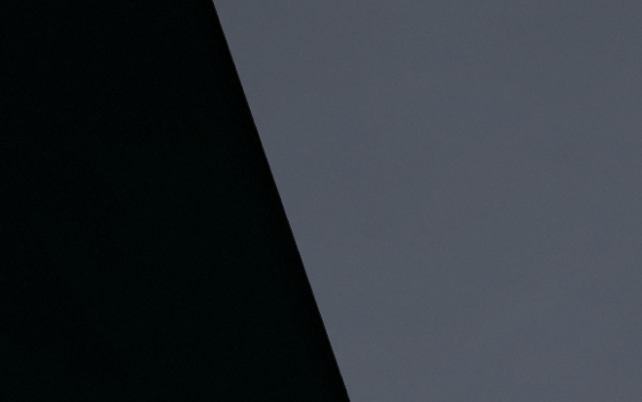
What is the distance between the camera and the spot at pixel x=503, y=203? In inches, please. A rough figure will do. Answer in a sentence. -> Its depth is about 17 in.
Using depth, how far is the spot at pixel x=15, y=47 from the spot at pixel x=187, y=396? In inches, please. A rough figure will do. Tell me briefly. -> ~2 in
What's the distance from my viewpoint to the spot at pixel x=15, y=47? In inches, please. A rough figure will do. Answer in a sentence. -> It's roughly 18 in from the lens.
